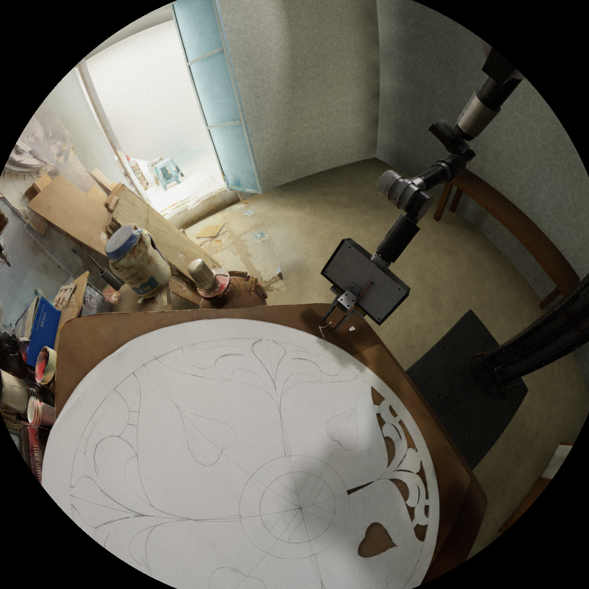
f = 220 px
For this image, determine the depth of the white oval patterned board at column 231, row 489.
~16.7 centimetres
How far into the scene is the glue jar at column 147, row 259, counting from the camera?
~35.7 centimetres
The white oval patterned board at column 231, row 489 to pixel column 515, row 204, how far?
~222.6 centimetres
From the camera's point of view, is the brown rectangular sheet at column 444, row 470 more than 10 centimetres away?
yes
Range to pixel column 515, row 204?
~99.2 centimetres
